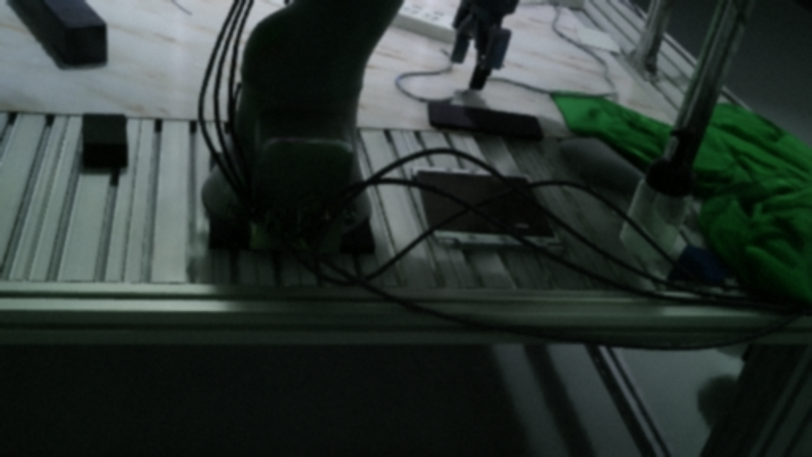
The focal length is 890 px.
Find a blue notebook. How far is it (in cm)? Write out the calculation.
Pixel: (701, 268)
Edges: (682, 252), (727, 275)
Apparent span = sqrt((727 - 682)^2 + (275 - 252)^2) = 51 px
Actual span ≈ 6.1 cm
Distance from the camera = focal length * actual span / apparent span = 890 * 6.1 / 51 = 106.5 cm
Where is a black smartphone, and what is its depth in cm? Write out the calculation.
Pixel: (505, 119)
Edges: (428, 113), (542, 129)
Apparent span = sqrt((542 - 428)^2 + (129 - 113)^2) = 115 px
Actual span ≈ 17.3 cm
Distance from the camera = focal length * actual span / apparent span = 890 * 17.3 / 115 = 133.9 cm
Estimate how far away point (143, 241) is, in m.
0.96
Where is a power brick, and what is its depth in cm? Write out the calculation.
Pixel: (100, 135)
Edges: (82, 140), (126, 140)
Apparent span = 126 - 82 = 44 px
Actual span ≈ 5.0 cm
Distance from the camera = focal length * actual span / apparent span = 890 * 5.0 / 44 = 101.1 cm
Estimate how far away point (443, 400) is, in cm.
190.7
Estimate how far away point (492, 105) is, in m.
1.40
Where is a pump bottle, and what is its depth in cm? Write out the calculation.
Pixel: (662, 186)
Edges: (645, 177), (691, 195)
Apparent span = sqrt((691 - 645)^2 + (195 - 177)^2) = 49 px
Actual span ≈ 5.8 cm
Distance from the camera = focal length * actual span / apparent span = 890 * 5.8 / 49 = 105.3 cm
